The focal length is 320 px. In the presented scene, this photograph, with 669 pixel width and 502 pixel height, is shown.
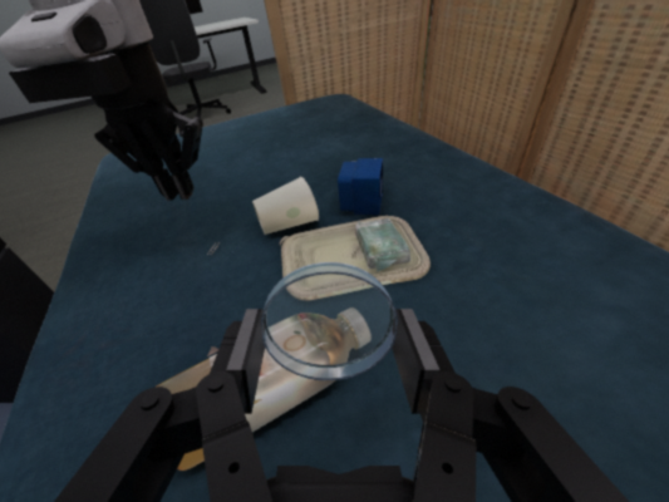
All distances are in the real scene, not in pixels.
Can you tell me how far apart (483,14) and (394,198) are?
63.3cm

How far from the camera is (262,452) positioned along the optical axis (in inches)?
9.95

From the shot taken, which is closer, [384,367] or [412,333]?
[412,333]

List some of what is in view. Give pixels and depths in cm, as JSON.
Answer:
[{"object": "white paper cup", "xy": [271, 206], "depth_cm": 43.7}, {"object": "green tissue packet", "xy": [374, 241], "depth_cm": 39.8}, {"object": "blue block", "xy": [353, 193], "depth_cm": 46.2}, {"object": "clear round lid", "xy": [311, 320], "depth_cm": 14.6}]

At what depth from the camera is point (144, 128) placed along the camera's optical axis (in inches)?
13.33

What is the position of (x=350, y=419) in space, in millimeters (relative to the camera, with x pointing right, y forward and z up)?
(13, 267, -142)

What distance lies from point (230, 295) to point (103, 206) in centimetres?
40.4

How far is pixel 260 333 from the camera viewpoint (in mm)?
133

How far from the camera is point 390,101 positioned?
1.102 metres

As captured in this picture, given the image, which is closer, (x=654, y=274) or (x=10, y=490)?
(x=10, y=490)

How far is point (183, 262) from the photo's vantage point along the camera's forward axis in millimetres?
439

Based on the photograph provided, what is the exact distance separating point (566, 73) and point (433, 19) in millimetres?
508

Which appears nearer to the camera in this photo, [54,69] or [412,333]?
[412,333]

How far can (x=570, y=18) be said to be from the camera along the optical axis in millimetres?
608

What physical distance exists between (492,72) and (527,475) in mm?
942

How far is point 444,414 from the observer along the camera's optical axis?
93 mm

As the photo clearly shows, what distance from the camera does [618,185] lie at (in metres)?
0.641

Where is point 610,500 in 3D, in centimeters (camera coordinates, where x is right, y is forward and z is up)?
(6.2, 7.6, -5.6)
